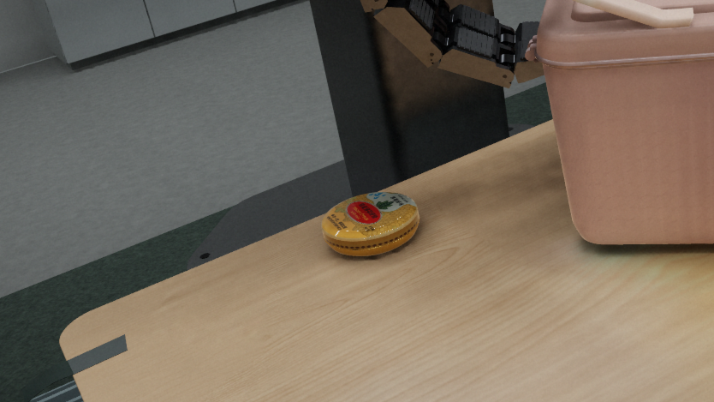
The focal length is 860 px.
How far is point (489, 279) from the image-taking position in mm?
555

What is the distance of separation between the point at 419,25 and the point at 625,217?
0.590 ft

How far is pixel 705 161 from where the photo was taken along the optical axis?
49.9cm

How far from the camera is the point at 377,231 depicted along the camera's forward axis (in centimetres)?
60.3

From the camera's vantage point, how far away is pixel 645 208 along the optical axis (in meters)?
0.526

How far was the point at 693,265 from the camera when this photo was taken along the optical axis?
0.525 meters

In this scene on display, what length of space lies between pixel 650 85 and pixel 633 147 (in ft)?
0.134

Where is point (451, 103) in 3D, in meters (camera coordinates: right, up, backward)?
(0.093, 0.096, -0.845)

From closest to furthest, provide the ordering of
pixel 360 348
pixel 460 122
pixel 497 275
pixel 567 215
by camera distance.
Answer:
1. pixel 360 348
2. pixel 497 275
3. pixel 567 215
4. pixel 460 122

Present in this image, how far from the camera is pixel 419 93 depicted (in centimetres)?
82.3

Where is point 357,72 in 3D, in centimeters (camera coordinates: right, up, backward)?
(0.0, 12.5, -84.2)

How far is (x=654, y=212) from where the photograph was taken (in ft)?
1.724

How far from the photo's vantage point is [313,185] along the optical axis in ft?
3.764

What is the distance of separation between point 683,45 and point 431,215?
0.240 meters

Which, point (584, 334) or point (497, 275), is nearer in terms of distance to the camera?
point (584, 334)

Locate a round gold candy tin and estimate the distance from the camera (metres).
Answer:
(364, 215), 0.625 metres

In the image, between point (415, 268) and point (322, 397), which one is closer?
point (322, 397)

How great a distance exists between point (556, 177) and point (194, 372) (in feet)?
1.035
